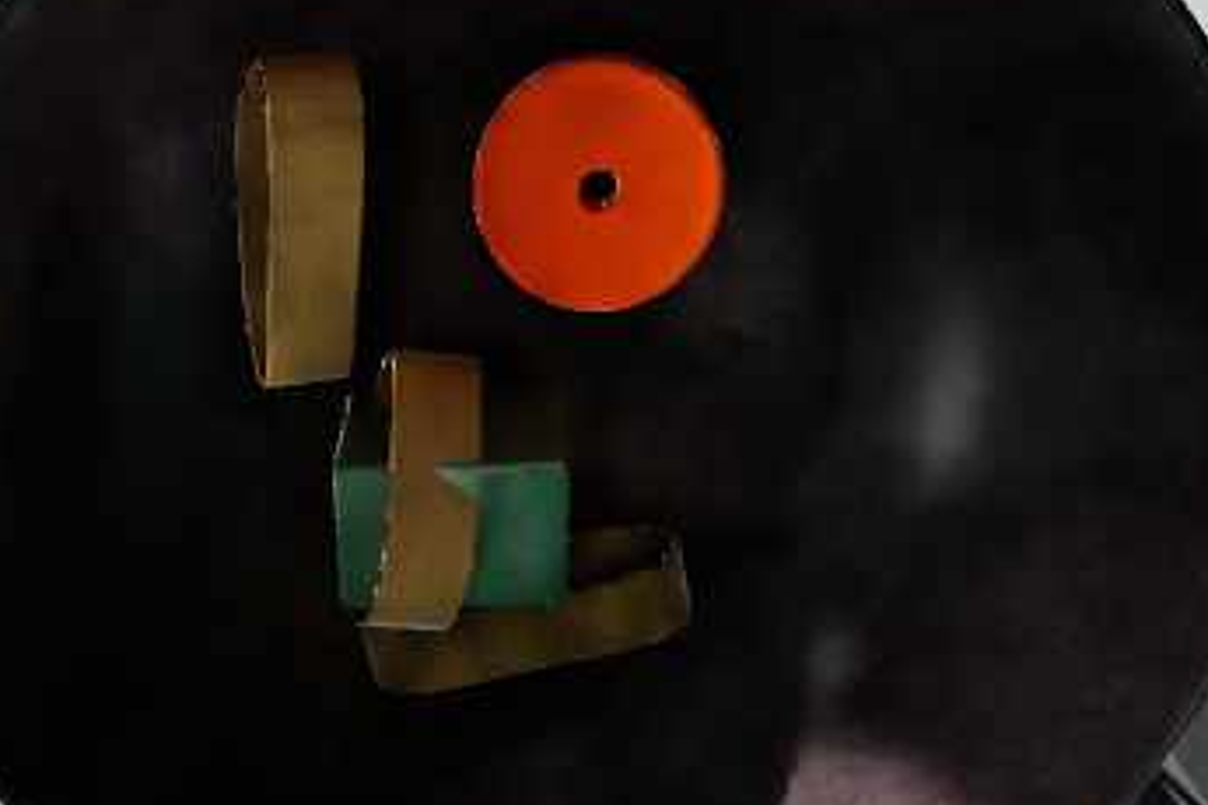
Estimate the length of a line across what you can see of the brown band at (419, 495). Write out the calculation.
Actual size ≈ 4.0 cm
Endpoints: (410, 625), (429, 354)
Size in pixels = √((429 − 410)² + (625 − 354)²) = 272 px
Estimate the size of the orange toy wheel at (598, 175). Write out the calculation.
Actual size ≈ 3.7 cm
Endpoints: (598, 52), (598, 310)
Size in pixels = 310 − 52 = 258 px
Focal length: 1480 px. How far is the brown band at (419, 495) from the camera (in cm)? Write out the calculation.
Distance from the camera = focal length × actual size / size in pixels = 1480 × 4.0 / 272 = 21.8 cm
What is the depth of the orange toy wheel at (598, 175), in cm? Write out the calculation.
Distance from the camera = focal length × actual size / size in pixels = 1480 × 3.7 / 258 = 21.2 cm
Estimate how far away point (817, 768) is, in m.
0.240
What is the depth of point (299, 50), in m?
0.204
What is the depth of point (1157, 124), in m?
0.171
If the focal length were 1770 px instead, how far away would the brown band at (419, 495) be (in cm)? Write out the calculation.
Distance from the camera = focal length × actual size / size in pixels = 1770 × 4.0 / 272 = 26.0 cm
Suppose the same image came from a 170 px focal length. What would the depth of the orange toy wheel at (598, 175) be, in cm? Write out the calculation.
Distance from the camera = focal length × actual size / size in pixels = 170 × 3.7 / 258 = 2.4 cm
